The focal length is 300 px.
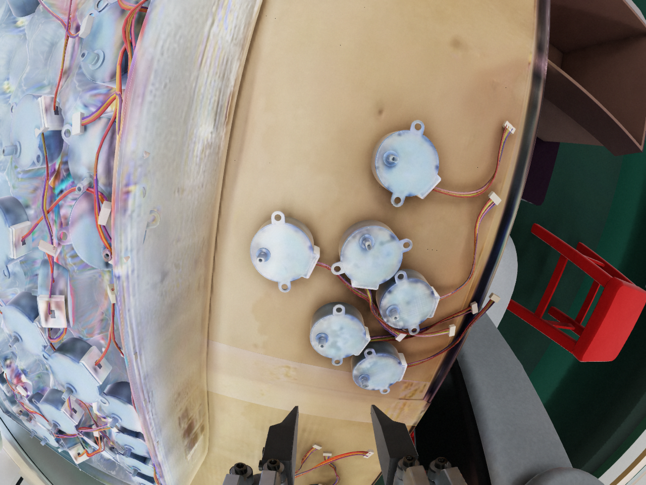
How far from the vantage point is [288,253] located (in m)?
0.17

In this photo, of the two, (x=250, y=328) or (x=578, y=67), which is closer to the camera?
(x=250, y=328)

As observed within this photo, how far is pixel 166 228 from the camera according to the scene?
0.417ft

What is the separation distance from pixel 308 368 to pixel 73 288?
0.17 m

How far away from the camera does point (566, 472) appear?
0.503 feet

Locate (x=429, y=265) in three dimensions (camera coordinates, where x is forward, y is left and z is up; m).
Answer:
(0.193, -0.072, -0.016)

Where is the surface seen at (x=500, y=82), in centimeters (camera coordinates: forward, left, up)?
(15.4, -11.7, 10.6)

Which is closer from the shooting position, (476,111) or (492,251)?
(476,111)

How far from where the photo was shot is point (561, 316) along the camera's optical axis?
0.98m

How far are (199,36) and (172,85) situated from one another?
26 millimetres

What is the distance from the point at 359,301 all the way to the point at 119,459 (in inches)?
10.34

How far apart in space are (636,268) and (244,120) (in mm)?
2032

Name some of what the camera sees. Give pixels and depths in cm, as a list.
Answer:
- motor [48, 299]: 9.7 cm
- grey round wired module [418, 167]: 15.7 cm

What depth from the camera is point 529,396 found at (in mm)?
307

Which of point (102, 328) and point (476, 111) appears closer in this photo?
point (102, 328)

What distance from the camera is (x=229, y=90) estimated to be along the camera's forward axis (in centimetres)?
14.2

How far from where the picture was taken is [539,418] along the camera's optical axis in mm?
266

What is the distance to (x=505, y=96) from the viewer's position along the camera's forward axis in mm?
156
